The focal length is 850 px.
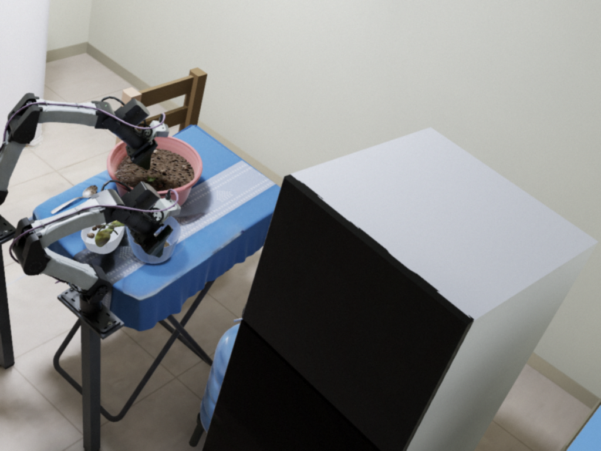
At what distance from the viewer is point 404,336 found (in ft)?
5.92

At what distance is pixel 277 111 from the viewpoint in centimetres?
441.1

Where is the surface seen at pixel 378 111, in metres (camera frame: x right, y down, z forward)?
(0.371, -0.537, 4.005)

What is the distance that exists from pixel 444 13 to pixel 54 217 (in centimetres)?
207.9

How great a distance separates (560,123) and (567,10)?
1.482 ft

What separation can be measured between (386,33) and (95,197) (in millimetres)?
1993

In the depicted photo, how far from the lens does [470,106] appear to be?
3.69m

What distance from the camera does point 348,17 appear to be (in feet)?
12.88

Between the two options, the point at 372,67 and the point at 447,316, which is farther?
the point at 372,67

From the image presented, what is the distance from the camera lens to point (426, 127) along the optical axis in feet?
12.69

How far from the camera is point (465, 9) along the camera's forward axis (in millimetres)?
3545

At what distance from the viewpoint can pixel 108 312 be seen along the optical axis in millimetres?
2508

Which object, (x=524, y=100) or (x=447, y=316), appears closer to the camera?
(x=447, y=316)

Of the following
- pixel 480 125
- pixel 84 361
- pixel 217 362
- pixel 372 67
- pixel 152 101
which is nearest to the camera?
pixel 84 361

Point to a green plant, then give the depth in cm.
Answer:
[101,236], 262.2 cm

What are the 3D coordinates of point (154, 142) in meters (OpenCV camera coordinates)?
(-0.468, -0.265, 2.718)

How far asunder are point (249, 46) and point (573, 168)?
70.49 inches

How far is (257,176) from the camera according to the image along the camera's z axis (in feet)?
10.17
